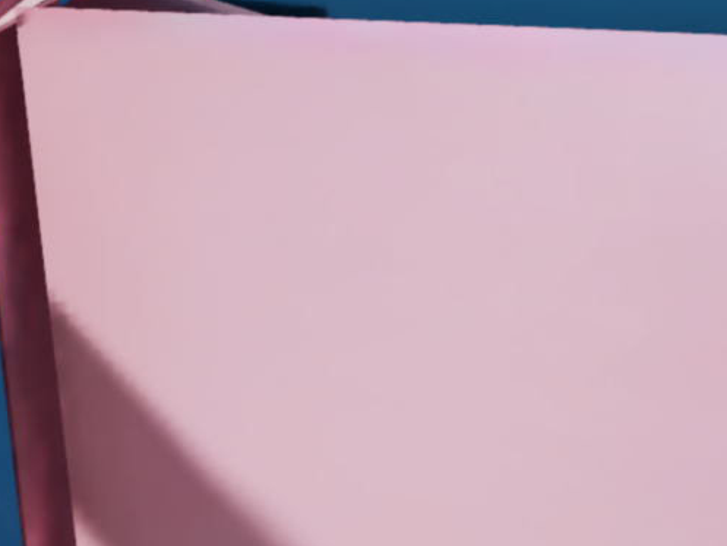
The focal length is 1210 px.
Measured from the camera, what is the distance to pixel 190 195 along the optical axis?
98 millimetres

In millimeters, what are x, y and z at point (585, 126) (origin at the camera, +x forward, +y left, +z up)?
(90, -17, 11)

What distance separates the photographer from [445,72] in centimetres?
9.1

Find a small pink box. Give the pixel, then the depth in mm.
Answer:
[274, 267], 99 mm

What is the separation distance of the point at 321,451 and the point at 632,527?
27 mm

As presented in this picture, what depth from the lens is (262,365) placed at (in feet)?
0.336

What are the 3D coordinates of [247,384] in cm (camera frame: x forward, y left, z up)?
(10.4, 1.0, -0.9)

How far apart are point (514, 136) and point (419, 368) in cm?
2.1

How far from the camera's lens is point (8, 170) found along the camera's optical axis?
0.360 ft

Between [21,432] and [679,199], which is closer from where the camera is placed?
[679,199]

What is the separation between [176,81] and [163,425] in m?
0.031

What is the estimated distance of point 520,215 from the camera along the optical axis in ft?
0.306

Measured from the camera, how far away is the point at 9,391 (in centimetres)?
10.6

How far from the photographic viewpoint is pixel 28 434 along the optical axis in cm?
11.5

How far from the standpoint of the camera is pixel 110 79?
0.315ft
